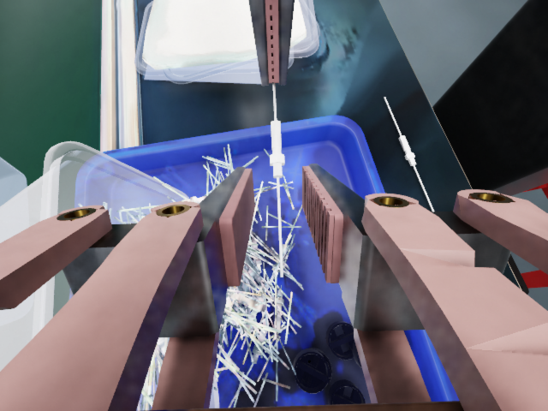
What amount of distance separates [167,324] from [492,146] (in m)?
0.34

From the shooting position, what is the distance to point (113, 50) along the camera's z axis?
0.29 m

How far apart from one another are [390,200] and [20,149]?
1.244 ft

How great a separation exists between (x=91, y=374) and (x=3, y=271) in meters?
0.02

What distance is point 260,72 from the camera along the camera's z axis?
133 millimetres

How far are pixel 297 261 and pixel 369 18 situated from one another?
320 mm

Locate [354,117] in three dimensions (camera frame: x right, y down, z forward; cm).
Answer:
(8.8, -9.6, 26.0)

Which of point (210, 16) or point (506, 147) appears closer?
point (506, 147)

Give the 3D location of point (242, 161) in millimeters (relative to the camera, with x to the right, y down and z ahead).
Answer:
(-31, -44, 239)

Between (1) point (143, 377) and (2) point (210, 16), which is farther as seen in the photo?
(2) point (210, 16)

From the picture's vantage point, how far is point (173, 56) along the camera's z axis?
0.26 metres

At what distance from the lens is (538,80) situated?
206 millimetres

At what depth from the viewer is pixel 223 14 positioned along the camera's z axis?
0.28 m

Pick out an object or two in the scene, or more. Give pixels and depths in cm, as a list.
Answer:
- black end cap (320,382): 17.2 cm
- translucent plastic container (225,80): 27.6 cm

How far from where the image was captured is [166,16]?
0.28 metres

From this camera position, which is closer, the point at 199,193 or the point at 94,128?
the point at 199,193

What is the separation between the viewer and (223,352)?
159 mm

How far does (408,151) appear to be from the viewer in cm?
24.0
